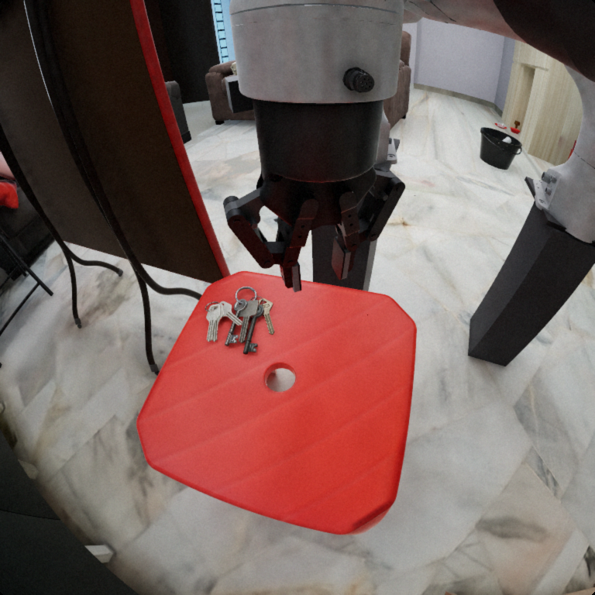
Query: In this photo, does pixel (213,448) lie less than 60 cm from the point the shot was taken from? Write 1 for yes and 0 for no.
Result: 1
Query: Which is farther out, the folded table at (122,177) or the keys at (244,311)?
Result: the folded table
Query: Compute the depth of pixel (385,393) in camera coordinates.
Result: 27 cm
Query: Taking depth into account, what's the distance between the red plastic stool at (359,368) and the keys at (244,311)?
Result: 15 cm
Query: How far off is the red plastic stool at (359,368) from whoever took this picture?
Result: 29 cm
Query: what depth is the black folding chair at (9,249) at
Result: 86 cm
